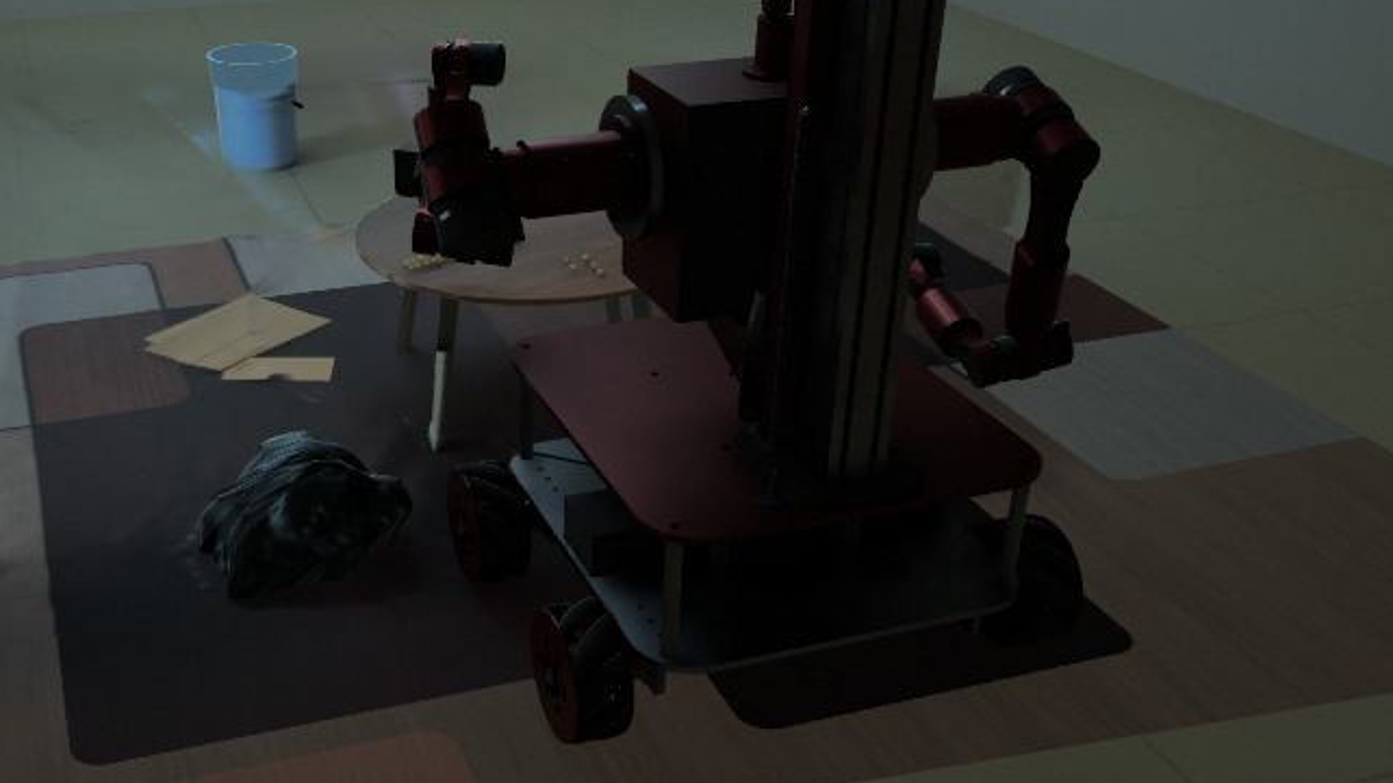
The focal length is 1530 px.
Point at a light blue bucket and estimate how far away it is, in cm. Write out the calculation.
Location: (252, 83)
Edges: (250, 43), (266, 175)
Size in pixels = sqrt((266 - 250)^2 + (175 - 43)^2) = 133 px
Physical size: about 35.8 cm
Depth = focal length * physical size / size in pixels = 1530 * 35.8 / 133 = 411.8 cm
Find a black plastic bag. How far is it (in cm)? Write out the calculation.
Location: (280, 493)
Edges: (228, 579), (359, 459)
Size in pixels = sqrt((359 - 228)^2 + (579 - 459)^2) = 178 px
Physical size: about 27.3 cm
Depth = focal length * physical size / size in pixels = 1530 * 27.3 / 178 = 234.7 cm
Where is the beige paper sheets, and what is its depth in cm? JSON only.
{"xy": [244, 328], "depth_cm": 305.3}
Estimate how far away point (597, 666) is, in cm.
187.1
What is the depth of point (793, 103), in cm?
167.4
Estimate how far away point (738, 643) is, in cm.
185.8
